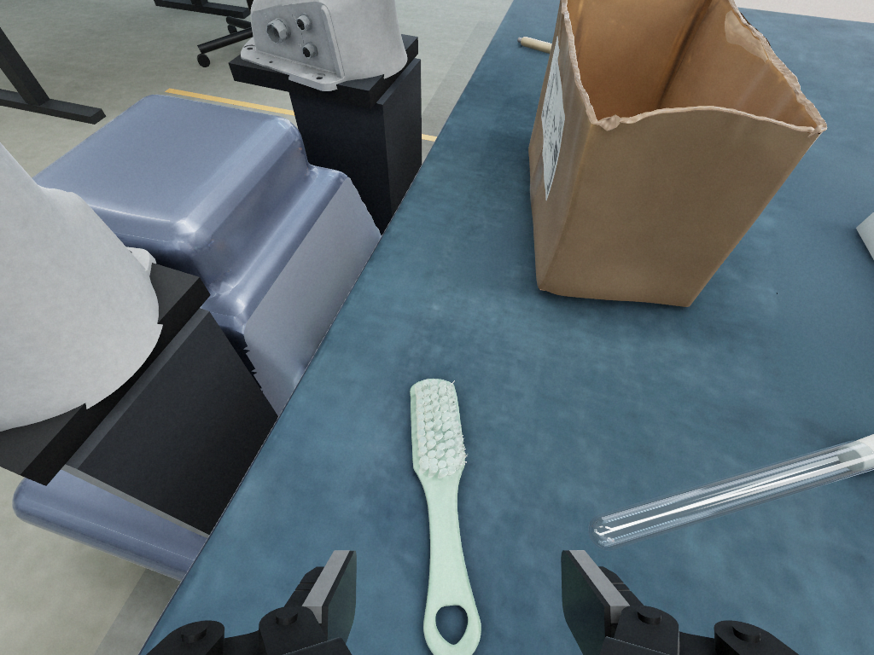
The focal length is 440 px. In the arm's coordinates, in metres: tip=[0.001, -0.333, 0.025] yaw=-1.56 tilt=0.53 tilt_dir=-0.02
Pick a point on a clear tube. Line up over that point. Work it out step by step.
Clear tube: pixel (634, 520)
Going straight down, the gripper lands at: (445, 606)
Error right in the image ≈ 0.109 m
Error up in the image ≈ 0.041 m
Image right, in the arm's axes = (cos(yaw), sin(yaw)) = (cos(-1.56), sin(-1.56)) = (0.011, -1.000)
Image up, in the arm's axes = (-sin(yaw), cos(yaw)) = (1.000, 0.011)
Move = error right × image right + error up × image up = 0.109 × (0.011, -1.000) + 0.041 × (1.000, 0.011) = (0.042, -0.109) m
Target = tip + move = (0.001, -0.333) + (0.042, -0.109) = (0.043, -0.442) m
Length of the move = √(0.042² + (-0.109)²) = 0.117 m
Already lined up (within 0.02 m)? 0.117 ≥ 0.02, so no
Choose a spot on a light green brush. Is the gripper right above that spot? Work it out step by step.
Light green brush: pixel (439, 408)
Going straight down, the gripper lands at: (445, 606)
Error right in the image ≈ -0.004 m
Error up in the image ≈ 0.117 m
Image right, in the arm's axes = (cos(yaw), sin(yaw)) = (cos(-1.56), sin(-1.56)) = (0.011, -1.000)
Image up, in the arm's axes = (-sin(yaw), cos(yaw)) = (1.000, 0.011)
Move = error right × image right + error up × image up = -0.004 × (0.011, -1.000) + 0.117 × (1.000, 0.011) = (0.117, 0.005) m
Target = tip + move = (0.001, -0.333) + (0.117, 0.005) = (0.118, -0.328) m
Length of the move = √(0.117² + 0.005²) = 0.117 m
Lined up (within 0.02 m)? 0.117 ≥ 0.02, so no
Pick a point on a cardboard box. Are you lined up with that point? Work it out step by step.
Cardboard box: pixel (615, 189)
Going straight down, the gripper lands at: (445, 606)
Error right in the image ≈ 0.109 m
Error up in the image ≈ 0.224 m
Image right, in the arm's axes = (cos(yaw), sin(yaw)) = (cos(-1.56), sin(-1.56)) = (0.011, -1.000)
Image up, in the arm's axes = (-sin(yaw), cos(yaw)) = (1.000, 0.011)
Move = error right × image right + error up × image up = 0.109 × (0.011, -1.000) + 0.224 × (1.000, 0.011) = (0.225, -0.107) m
Target = tip + move = (0.001, -0.333) + (0.225, -0.107) = (0.226, -0.440) m
Length of the move = √(0.225² + (-0.107)²) = 0.249 m
Lined up (within 0.02 m)? 0.249 ≥ 0.02, so no
